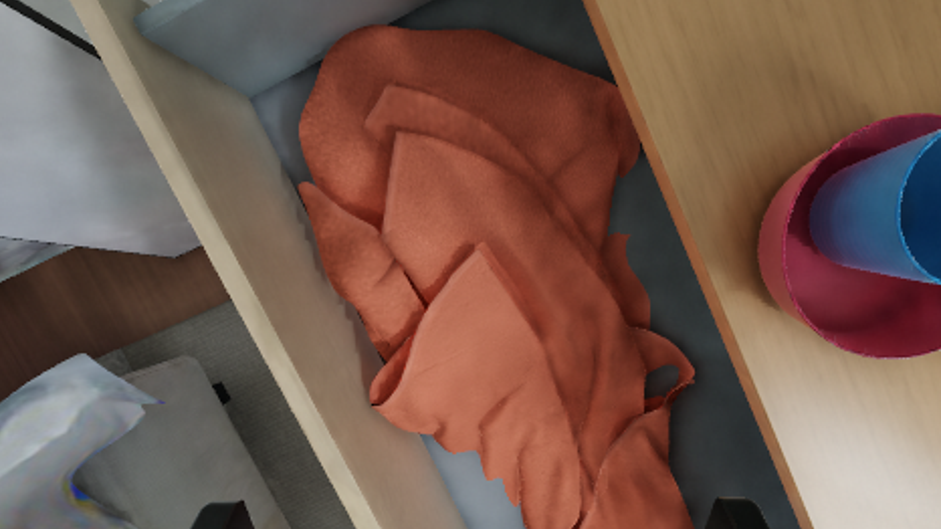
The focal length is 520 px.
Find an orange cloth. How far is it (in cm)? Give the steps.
Pixel: (453, 265)
Endpoints: (375, 376), (649, 312)
Apparent size = √((649 − 375)² + (376 − 312)²) = 281 px
Real size ≈ 28.4 cm
Distance = focal length × real size ÷ apparent size = 520 × 28.4 ÷ 281 = 52.6 cm
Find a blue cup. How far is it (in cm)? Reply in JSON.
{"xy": [905, 198], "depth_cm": 29.4}
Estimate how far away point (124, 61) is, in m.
0.342
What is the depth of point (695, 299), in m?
0.542
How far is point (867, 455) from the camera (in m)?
0.322
